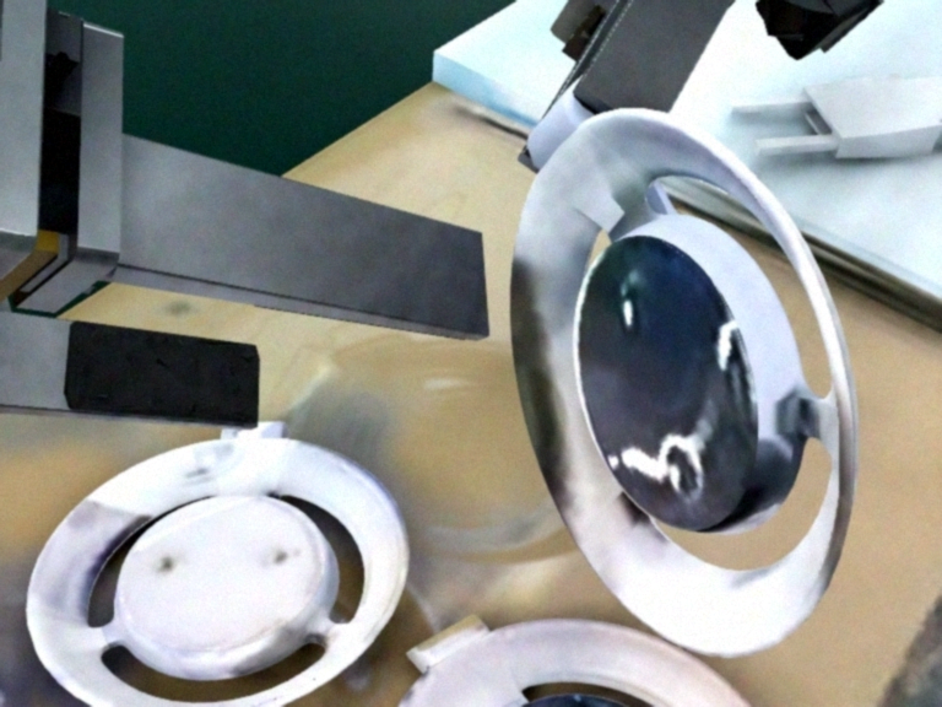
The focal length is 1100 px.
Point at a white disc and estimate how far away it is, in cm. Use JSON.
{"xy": [237, 572], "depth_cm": 39.8}
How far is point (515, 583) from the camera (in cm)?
43.9
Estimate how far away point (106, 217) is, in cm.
15.6
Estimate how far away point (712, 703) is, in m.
0.388
